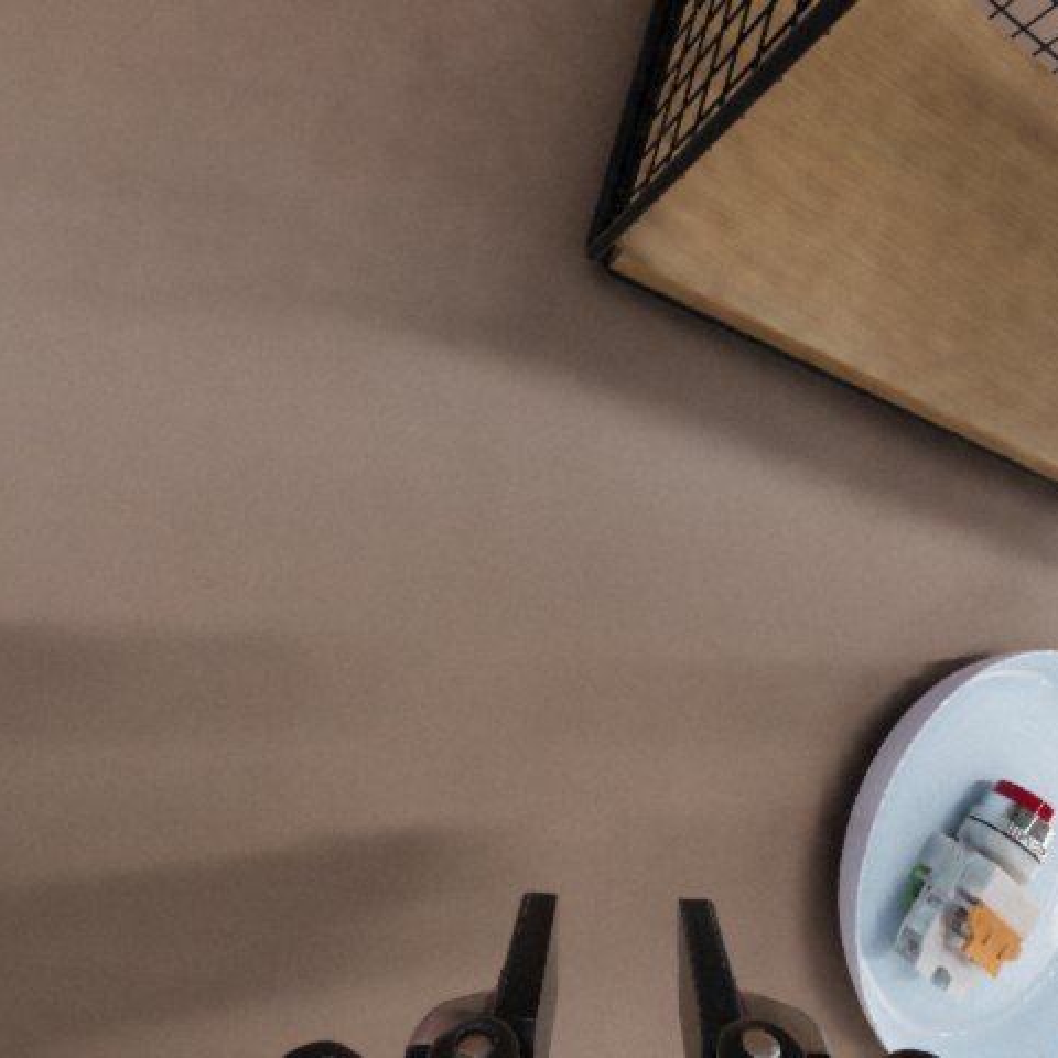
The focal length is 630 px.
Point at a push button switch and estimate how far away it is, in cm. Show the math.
Pixel: (1012, 838)
Endpoints: (931, 980), (1026, 790)
Size in the image = √((1026 − 931)² + (980 − 790)²) = 212 px
Actual size ≈ 8.4 cm
Depth = focal length × actual size / size in the image = 630 × 8.4 / 212 = 25.0 cm
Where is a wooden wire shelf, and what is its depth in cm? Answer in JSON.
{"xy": [920, 243], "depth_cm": 23.1}
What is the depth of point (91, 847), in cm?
16.0
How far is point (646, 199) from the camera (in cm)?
15.8
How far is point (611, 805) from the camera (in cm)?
21.4
